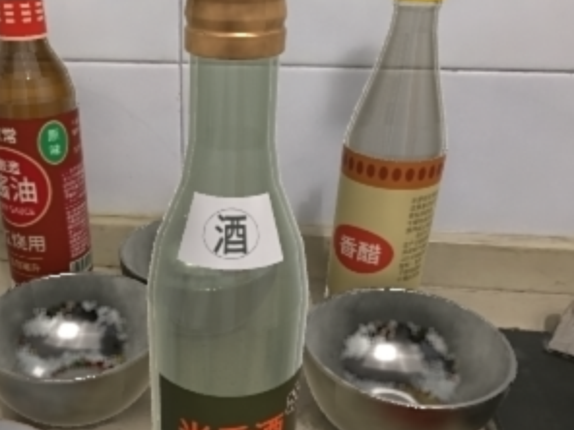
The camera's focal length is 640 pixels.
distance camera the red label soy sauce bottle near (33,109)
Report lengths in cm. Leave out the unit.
37.8

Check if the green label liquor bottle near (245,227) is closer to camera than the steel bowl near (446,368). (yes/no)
Yes

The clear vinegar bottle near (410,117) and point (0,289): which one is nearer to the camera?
clear vinegar bottle near (410,117)

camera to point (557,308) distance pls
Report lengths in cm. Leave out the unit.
50.5

